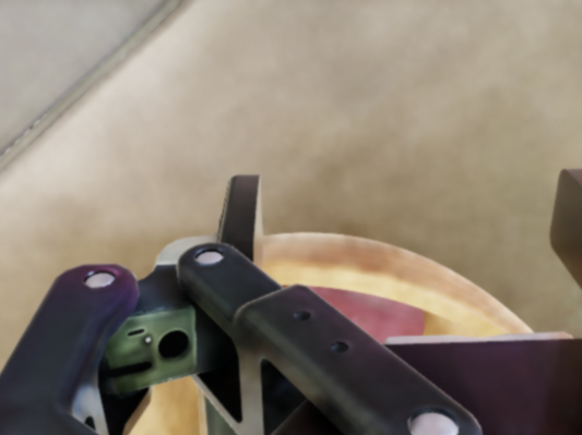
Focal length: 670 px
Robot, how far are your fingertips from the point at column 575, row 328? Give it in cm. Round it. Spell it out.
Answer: thirty centimetres
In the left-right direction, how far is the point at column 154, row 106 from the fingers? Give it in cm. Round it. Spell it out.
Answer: ten centimetres to the left
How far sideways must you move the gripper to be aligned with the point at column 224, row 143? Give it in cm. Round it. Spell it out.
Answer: seven centimetres to the left
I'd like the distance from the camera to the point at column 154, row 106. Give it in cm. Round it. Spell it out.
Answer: thirty-six centimetres
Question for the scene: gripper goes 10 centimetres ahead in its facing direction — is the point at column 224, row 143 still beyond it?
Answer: yes
